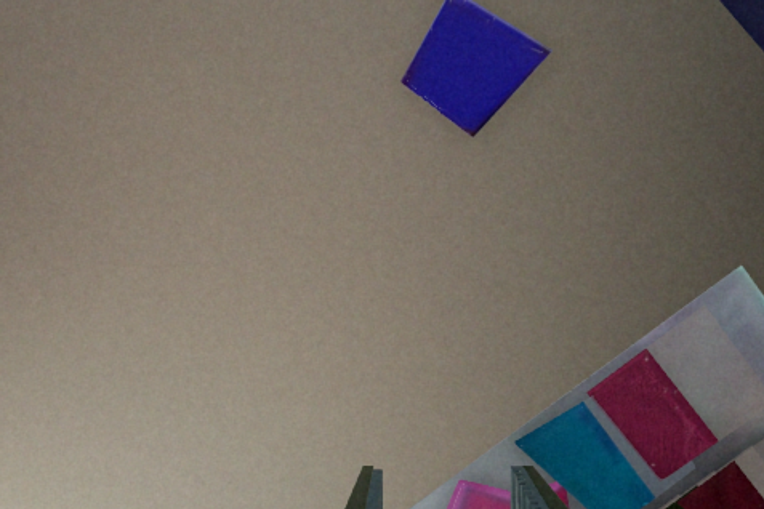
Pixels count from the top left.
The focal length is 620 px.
Is it a move to the right to line the TCP up with the blue packet located at 484,52? (yes/no)
Yes.

Shift the hand to face pixel 759,416: how much over and up or down in m? Positive means right and down.
(0.155, -0.006)

Is pixel 529,47 positioned less than 0.1 metres from the arm's fingertips? (yes/no)
No.

Estimate the distance between the fingertips and pixel 732,288. Give it in m.
0.172

Self-check: in my camera frame, up or down to aim at the blue packet located at 484,52?
up

